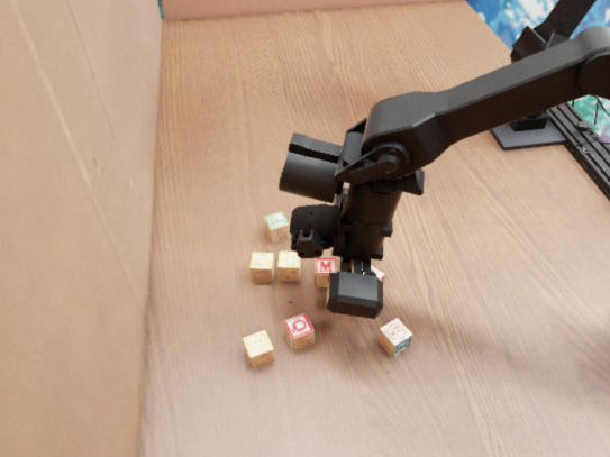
[INFO] d(the block at <262, 354>, the surface at <264, 303>) (inches): 3.9
[INFO] measured depth of the block at <262, 354> (inches): 24.3
[INFO] the surface at <14, 62> distance from lens (inches): 14.7
